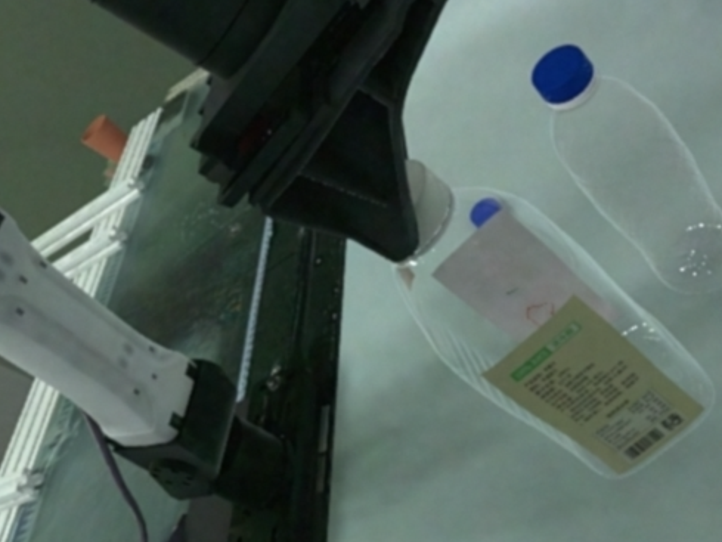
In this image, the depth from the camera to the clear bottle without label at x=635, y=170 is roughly 39.0 cm.
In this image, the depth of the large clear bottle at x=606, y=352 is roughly 33.1 cm.
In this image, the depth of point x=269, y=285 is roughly 83.3 cm.
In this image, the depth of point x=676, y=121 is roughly 57.9 cm.
